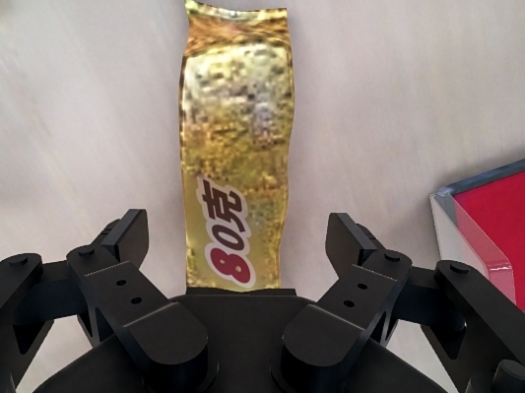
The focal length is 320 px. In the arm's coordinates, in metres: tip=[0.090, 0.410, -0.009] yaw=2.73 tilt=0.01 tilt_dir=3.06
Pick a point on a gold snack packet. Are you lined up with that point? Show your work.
Gold snack packet: at (230, 88)
Where the gripper would land: (237, 209)
Error right in the picture ≈ -0.005 m
Error up in the picture ≈ 0.063 m
Picture right, in the arm's axes = (cos(yaw), sin(yaw)) = (cos(2.73), sin(2.73)) = (-0.916, 0.400)
Picture up, in the arm's axes = (-sin(yaw), cos(yaw)) = (-0.400, -0.916)
Move = error right × picture right + error up × picture up = -0.005 × (-0.916, 0.400) + 0.063 × (-0.400, -0.916) = (-0.021, -0.060) m
New position = tip + move = (0.090, 0.410) + (-0.021, -0.060) = (0.069, 0.350) m
Distance to move = √((-0.021)² + (-0.060)²) = 0.064 m
Lined up (within 0.02 m)? 0.064 ≥ 0.02, so no
